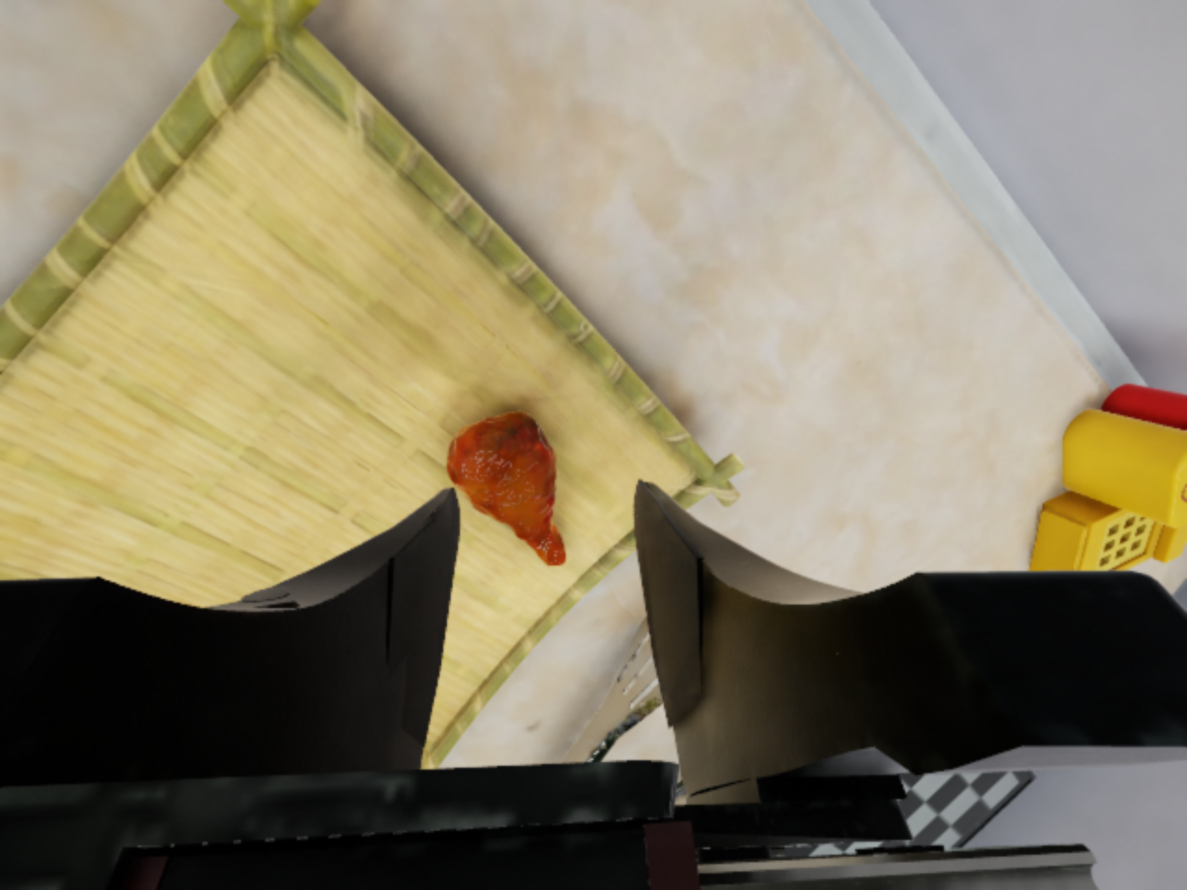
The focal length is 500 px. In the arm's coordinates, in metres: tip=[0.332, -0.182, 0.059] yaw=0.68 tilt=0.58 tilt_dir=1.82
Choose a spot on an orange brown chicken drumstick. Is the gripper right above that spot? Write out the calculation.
Orange brown chicken drumstick: at (485, 464)
Where the gripper would land: (526, 437)
Gap right in the image: about -0.015 m
Gap up in the image: about -0.007 m
Image right, in the arm's axes = (cos(yaw), sin(yaw)) = (cos(0.68), sin(0.68)) = (0.778, 0.629)
Image up, in the arm's axes = (-sin(yaw), cos(yaw)) = (-0.629, 0.778)
Move = gap right * image right + gap up * image up = -0.015 * (0.778, 0.629) + (-0.007) * (-0.629, 0.778) = (-0.007, -0.015) m
Target = tip + move = (0.332, -0.182) + (-0.007, -0.015) = (0.325, -0.197) m
Length of the move = sqrt((-0.007)^2 + (-0.015)^2) = 0.017 m
Lined up (within 0.02 m)? 0.017 < 0.02, so yes
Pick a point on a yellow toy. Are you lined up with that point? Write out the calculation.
Yellow toy: at (1143, 468)
Where the gripper would land: (526, 437)
Gap right in the image: about 0.363 m
Gap up in the image: about -0.052 m
Image right, in the arm's axes = (cos(yaw), sin(yaw)) = (cos(0.68), sin(0.68)) = (0.778, 0.629)
Image up, in the arm's axes = (-sin(yaw), cos(yaw)) = (-0.629, 0.778)
Move = gap right * image right + gap up * image up = 0.363 * (0.778, 0.629) + (-0.052) * (-0.629, 0.778) = (0.315, 0.188) m
Target = tip + move = (0.332, -0.182) + (0.315, 0.188) = (0.647, 0.006) m
Length of the move = sqrt(0.315^2 + 0.188^2) = 0.367 m
Lined up (within 0.02 m)? 0.367 >= 0.02, so no
